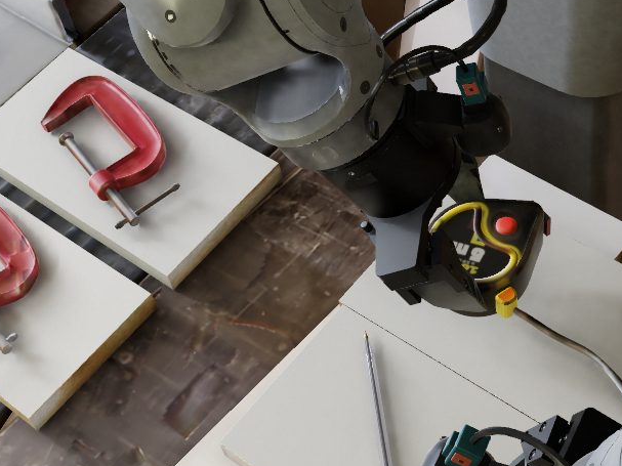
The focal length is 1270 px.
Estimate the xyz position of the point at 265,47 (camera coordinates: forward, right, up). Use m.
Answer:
(0.594, -0.021, 0.087)

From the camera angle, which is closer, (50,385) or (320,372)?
(320,372)

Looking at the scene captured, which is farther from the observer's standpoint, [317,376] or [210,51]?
[317,376]

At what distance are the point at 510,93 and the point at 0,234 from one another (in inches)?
17.04

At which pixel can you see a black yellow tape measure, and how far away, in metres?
(497, 268), 0.760 metres

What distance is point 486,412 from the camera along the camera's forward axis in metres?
0.772

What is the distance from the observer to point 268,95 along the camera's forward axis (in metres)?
0.665

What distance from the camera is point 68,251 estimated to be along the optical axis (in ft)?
3.109

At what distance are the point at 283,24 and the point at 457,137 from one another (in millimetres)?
142

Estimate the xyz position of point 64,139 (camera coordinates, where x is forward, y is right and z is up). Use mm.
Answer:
(1003, -196, 74)

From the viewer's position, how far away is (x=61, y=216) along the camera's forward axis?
99.2cm

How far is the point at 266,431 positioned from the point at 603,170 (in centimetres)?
42.7

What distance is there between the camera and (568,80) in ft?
3.205

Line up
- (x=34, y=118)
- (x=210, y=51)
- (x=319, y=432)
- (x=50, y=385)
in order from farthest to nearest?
(x=34, y=118) → (x=50, y=385) → (x=319, y=432) → (x=210, y=51)

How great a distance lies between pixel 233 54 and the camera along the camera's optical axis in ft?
1.968

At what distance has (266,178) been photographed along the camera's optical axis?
0.963 meters

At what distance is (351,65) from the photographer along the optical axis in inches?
24.54

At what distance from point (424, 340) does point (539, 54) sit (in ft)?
0.933
